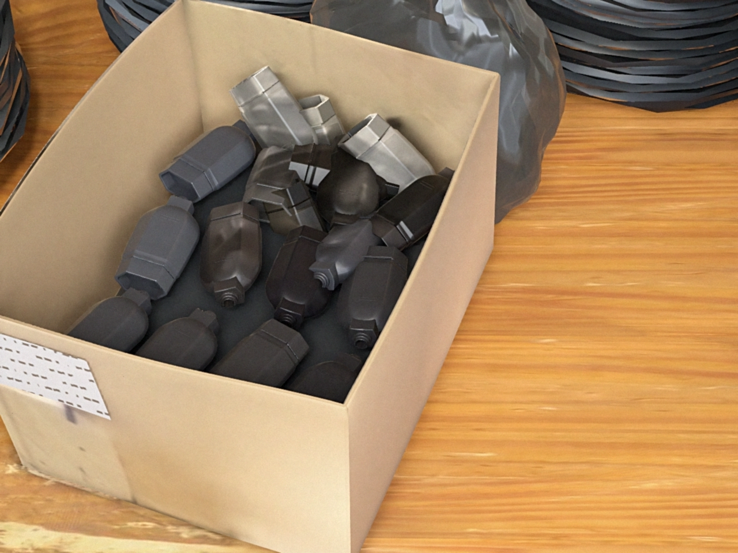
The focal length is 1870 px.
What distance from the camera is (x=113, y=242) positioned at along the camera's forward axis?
4.561 ft

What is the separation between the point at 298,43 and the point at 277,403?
0.35 m

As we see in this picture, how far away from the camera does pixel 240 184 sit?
1.40 meters

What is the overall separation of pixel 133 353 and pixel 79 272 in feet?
0.32

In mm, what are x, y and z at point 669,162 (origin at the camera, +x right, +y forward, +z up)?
(246, 1527, 94)

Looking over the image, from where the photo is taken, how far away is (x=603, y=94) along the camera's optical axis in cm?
153.7

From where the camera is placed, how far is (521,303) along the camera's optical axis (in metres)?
1.42

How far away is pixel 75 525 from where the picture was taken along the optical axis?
128.4 cm

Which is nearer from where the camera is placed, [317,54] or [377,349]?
[377,349]

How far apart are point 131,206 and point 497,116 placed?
0.28m

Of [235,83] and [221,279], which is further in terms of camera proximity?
[235,83]

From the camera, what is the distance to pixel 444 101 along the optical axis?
1.37 meters

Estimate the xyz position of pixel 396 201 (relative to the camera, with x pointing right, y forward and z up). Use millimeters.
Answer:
(20, 1351, 54)

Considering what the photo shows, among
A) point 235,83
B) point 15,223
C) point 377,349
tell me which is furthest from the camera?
point 235,83

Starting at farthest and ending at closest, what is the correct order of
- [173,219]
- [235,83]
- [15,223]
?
[235,83]
[173,219]
[15,223]

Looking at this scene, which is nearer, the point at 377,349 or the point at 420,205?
the point at 377,349

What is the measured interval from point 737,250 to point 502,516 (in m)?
0.32

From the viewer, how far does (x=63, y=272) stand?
4.355 ft

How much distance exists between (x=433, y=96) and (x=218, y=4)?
176 millimetres

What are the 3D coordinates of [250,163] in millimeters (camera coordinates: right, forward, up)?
(-89, 1403, 85)

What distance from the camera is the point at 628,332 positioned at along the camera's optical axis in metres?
1.40

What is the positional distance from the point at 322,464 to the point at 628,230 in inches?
16.19

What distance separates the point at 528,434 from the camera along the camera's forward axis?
4.382 feet
